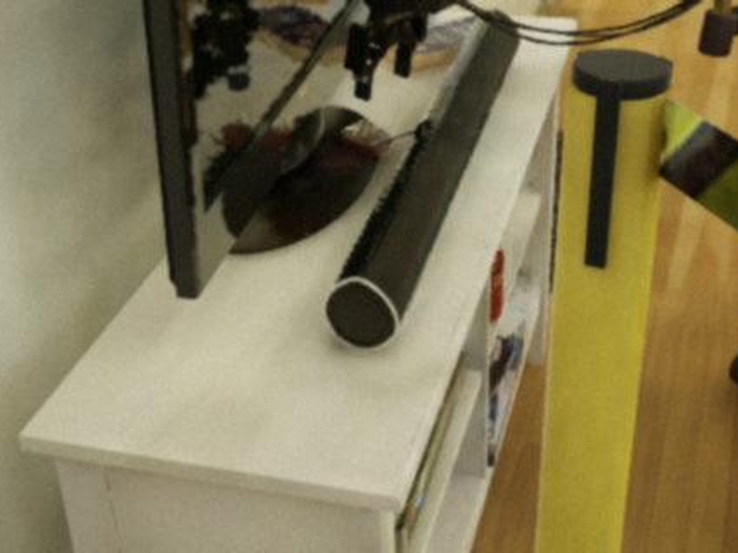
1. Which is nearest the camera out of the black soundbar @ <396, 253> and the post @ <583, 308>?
The post
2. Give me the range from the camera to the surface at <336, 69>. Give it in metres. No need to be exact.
1.6 m
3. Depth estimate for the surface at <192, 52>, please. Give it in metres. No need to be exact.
1.1 m
